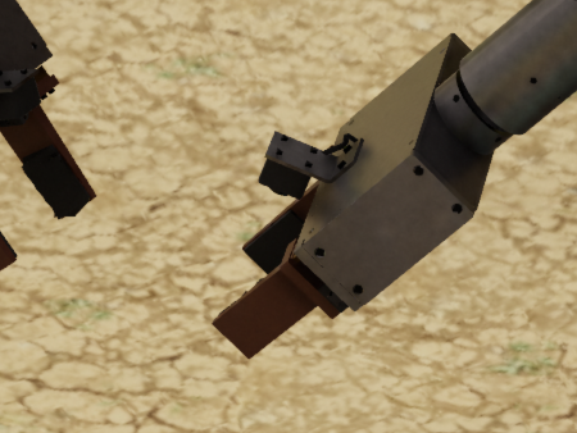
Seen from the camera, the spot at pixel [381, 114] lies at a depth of 6.5 feet.
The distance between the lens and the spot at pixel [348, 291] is 6.3 feet.
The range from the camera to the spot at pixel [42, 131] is 6.9 feet.
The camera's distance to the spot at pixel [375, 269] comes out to 6.2 feet.
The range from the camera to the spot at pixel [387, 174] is 6.1 feet.
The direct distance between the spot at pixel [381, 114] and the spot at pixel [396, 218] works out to 0.3 feet.
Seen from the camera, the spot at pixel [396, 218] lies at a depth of 6.2 feet.
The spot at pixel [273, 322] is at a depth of 6.4 feet.
